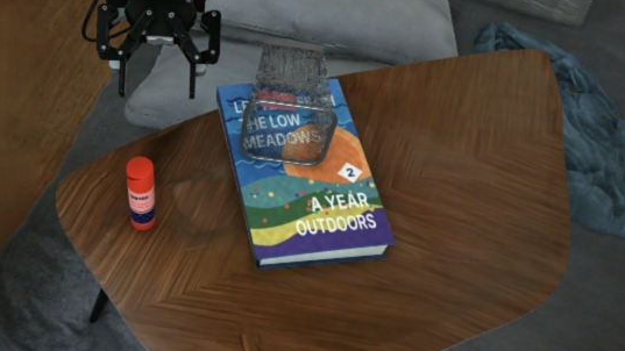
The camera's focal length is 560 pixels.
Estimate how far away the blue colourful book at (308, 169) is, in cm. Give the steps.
True span ≈ 16.4 cm
Opposite edges: (237, 187), (365, 156)
Span in pixels = √((365 - 237)² + (187 - 156)²) = 132 px
Distance = focal length · true span / span in pixels = 560 · 16.4 / 132 = 69.6 cm
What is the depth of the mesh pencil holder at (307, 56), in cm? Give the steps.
True span ≈ 14.7 cm
Opposite edges: (283, 162), (301, 43)
Span in pixels = √((301 - 283)² + (162 - 43)²) = 120 px
Distance = focal length · true span / span in pixels = 560 · 14.7 / 120 = 68.6 cm
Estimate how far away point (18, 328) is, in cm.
100.6
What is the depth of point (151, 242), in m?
0.630
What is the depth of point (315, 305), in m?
0.606
